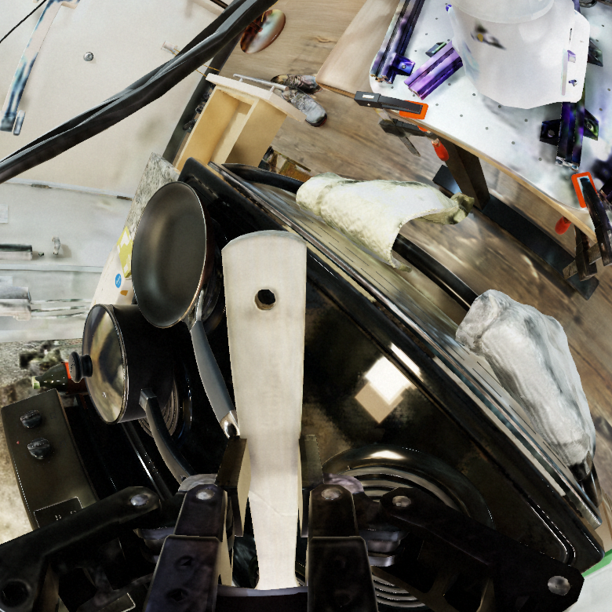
[request] Please report the distance between the lens and point (291, 336). Use cm. No need to be exact.
[reply] 11
[request] Depth estimate for the grey frying pan at (187, 246), please. Use cm. No need to be exact.
[reply] 46
[request] Report the depth value at the spatula at (272, 457). Use cm. No need to be exact.
[reply] 12
[request] How far is the clear glass lid at (101, 384) from me, looking through this camera in cm? No need to be exact.
[reply] 43
[request] Tell me the distance from the camera to the white towel at (521, 334). Use cm. No need to be exact.
[reply] 28
